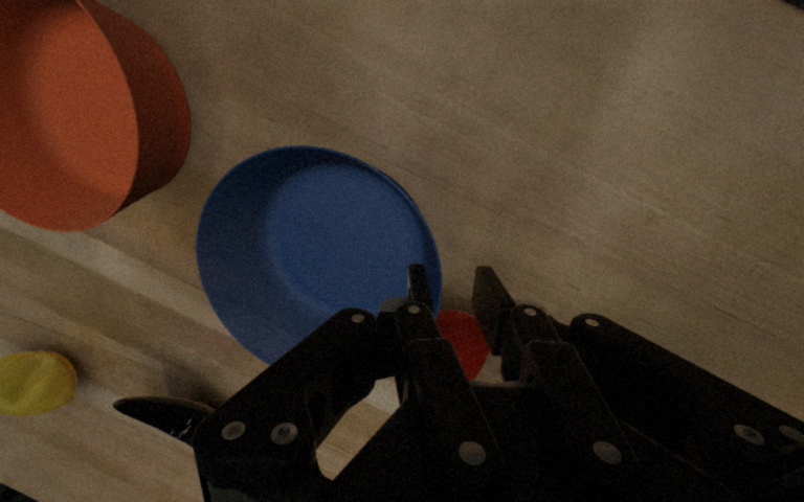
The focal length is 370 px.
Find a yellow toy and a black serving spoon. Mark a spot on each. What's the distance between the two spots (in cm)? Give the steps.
Yellow toy: at (29, 371), depth ≈ 26.6 cm
Black serving spoon: at (175, 411), depth ≈ 27.7 cm
Difference in the image plane ≈ 10.5 cm
Depth difference = 27.7 - 26.6 = 1.1 cm
Total distance = sqrt(difference in the image plane^2 + depth difference^2) = sqrt(10.5^2 + 1.1^2) = 10.6 cm
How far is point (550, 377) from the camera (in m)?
0.086
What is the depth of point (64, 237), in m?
0.250
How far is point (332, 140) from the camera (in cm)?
19.6
